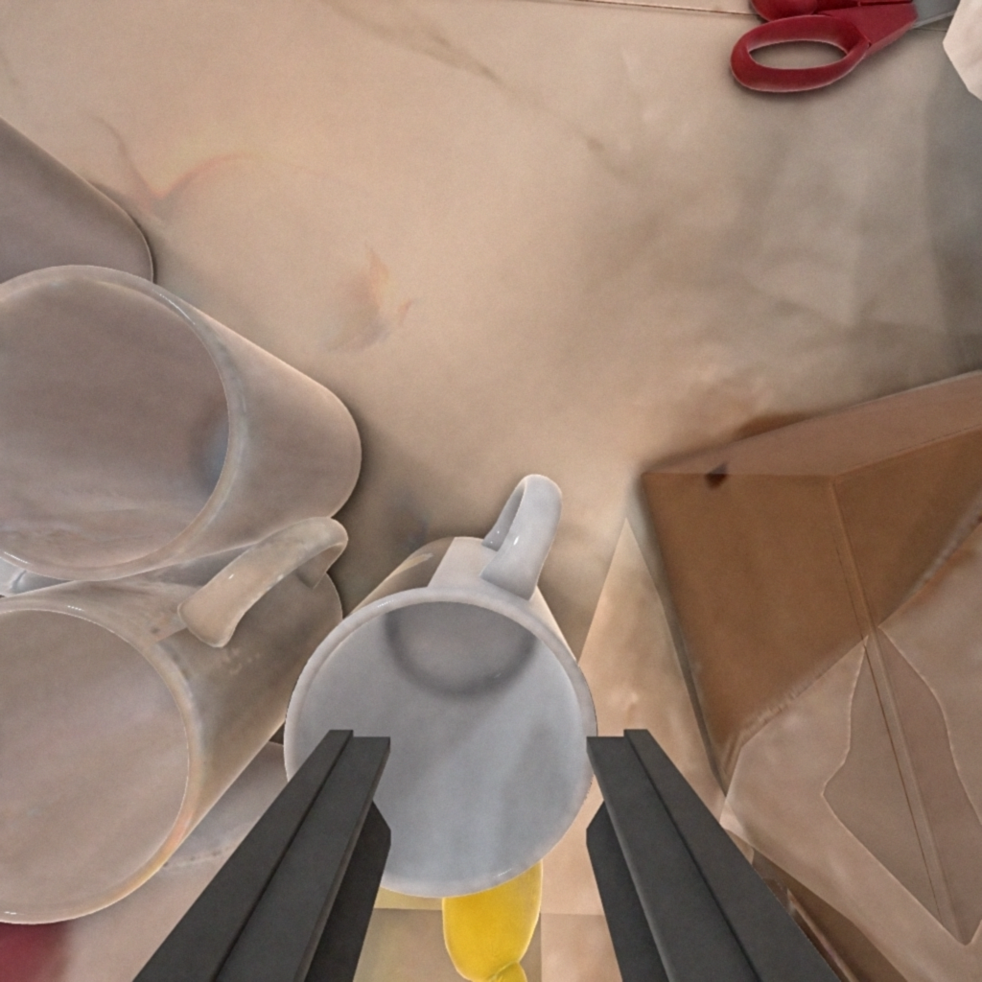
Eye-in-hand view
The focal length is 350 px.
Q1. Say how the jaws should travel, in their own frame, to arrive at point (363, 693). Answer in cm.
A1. 4.8 centimeters to the left, 2.0 centimeters down, 6.6 centimeters forward

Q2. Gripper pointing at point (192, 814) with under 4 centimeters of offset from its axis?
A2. no

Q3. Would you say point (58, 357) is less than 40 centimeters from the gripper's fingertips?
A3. yes

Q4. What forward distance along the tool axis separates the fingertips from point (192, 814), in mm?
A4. 22 millimeters

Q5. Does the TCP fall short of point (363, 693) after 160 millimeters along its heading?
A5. no

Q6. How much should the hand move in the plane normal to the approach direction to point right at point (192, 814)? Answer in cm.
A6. 7.6 centimeters to the left, 2.5 centimeters down

